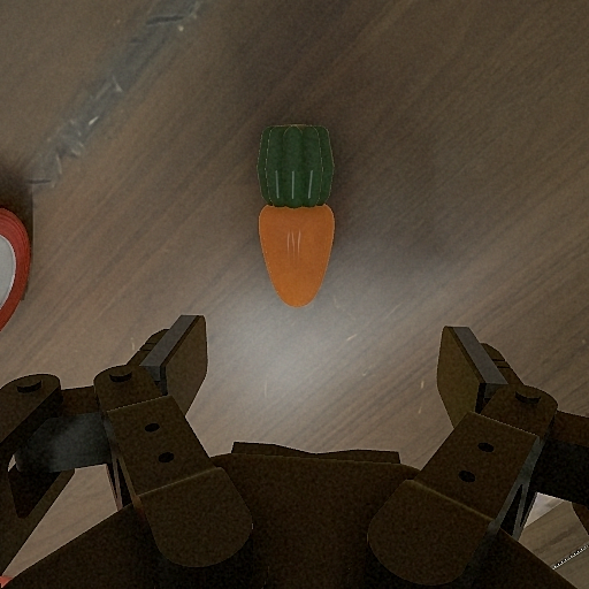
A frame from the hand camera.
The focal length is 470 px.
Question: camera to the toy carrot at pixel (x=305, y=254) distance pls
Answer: 0.231 m

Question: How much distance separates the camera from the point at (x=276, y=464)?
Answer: 0.082 m

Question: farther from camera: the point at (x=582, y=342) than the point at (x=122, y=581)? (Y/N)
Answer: Y

